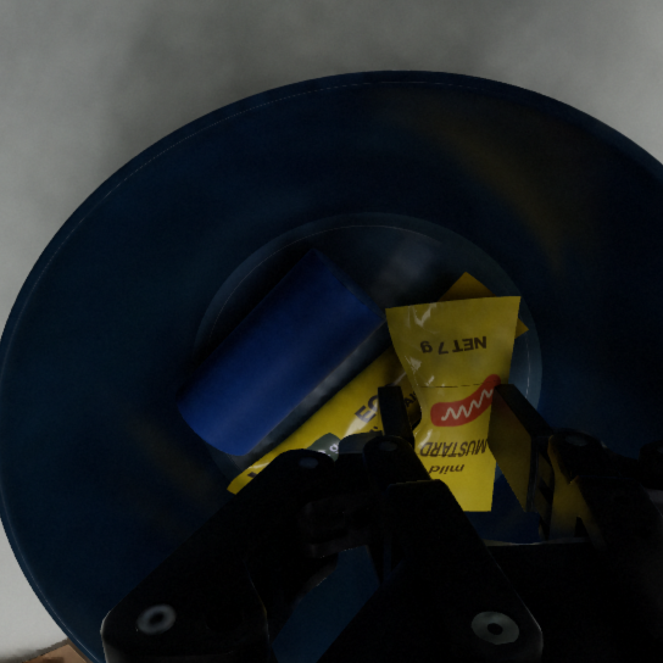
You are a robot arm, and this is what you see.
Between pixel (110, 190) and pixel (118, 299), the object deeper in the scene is pixel (118, 299).
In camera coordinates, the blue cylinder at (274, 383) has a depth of 151 millimetres.
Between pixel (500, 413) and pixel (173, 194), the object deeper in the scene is pixel (500, 413).
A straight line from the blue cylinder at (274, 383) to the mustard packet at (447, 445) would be 59 millimetres long.
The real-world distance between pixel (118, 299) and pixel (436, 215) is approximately 90 millimetres.
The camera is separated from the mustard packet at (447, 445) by 168 millimetres.
